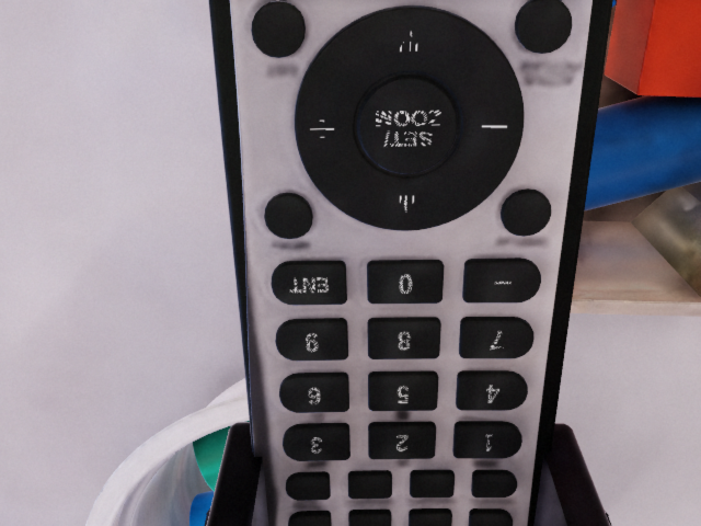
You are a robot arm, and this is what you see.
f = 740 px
how far away is the surface at (690,482) from the camera in this shot
Answer in meters. -> around 0.308 m
Is the distance from the camera to the surface at (523,458) greater than the distance to the surface at (156,190)? -> no
whether the surface at (244,519) is farther from the viewer than the surface at (141,370) -> no
How much farther off is the surface at (173,329) than the surface at (306,389)? Answer in meters. -> around 0.158 m
